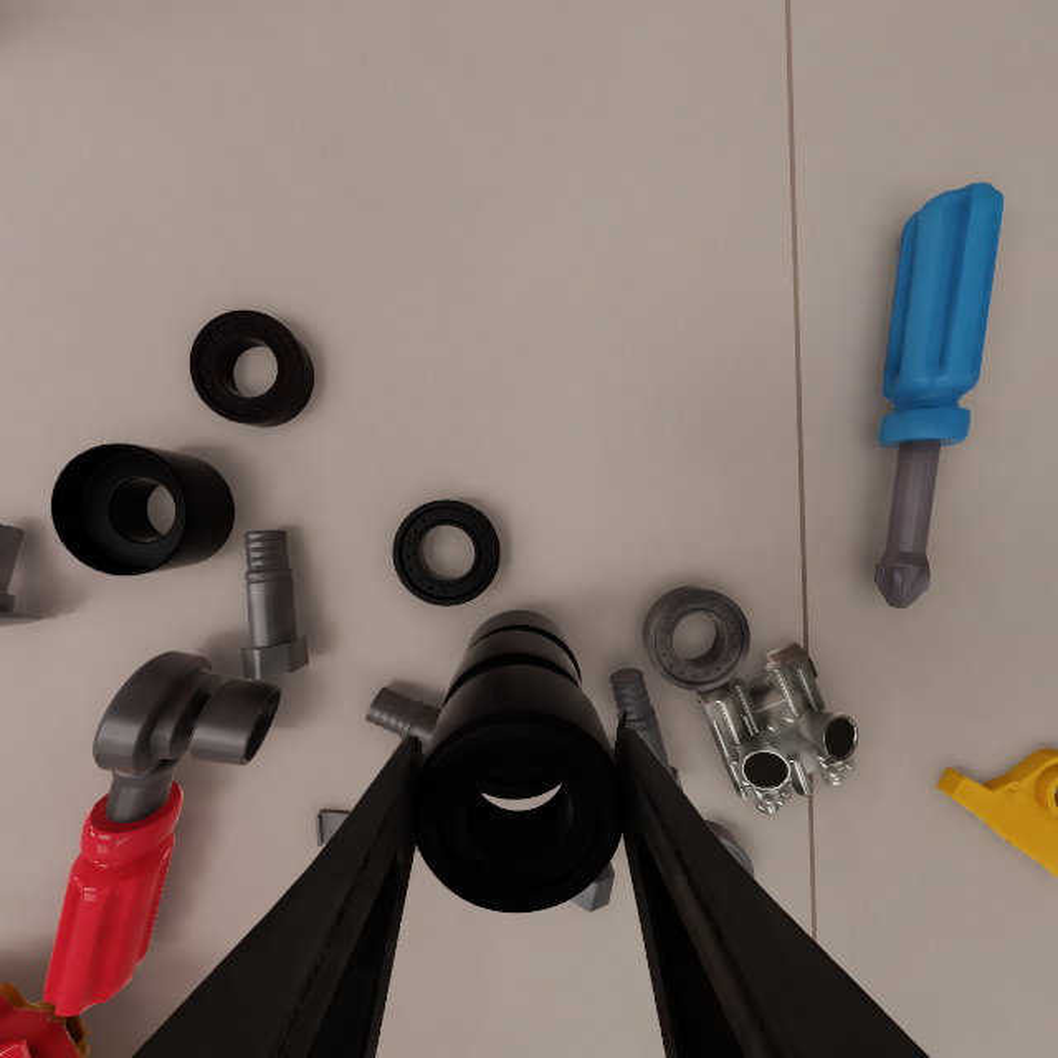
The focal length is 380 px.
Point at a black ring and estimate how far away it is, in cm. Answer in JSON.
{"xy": [291, 381], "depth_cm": 14.2}
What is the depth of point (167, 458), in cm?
13.0
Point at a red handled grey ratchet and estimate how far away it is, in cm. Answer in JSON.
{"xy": [98, 913], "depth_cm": 13.0}
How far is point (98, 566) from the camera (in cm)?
12.9
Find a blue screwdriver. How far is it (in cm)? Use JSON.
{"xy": [934, 295], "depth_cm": 13.5}
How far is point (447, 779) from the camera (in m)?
0.077
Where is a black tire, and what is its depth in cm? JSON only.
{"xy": [592, 817], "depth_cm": 7.9}
